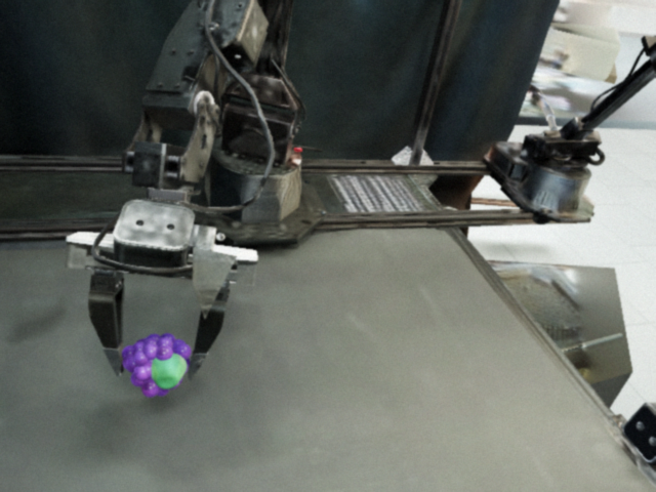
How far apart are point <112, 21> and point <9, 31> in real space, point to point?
130 millimeters

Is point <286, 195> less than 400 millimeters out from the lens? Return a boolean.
false

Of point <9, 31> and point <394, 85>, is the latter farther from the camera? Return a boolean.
true

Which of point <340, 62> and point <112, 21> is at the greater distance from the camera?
point <340, 62>

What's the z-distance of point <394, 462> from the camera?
539 millimeters

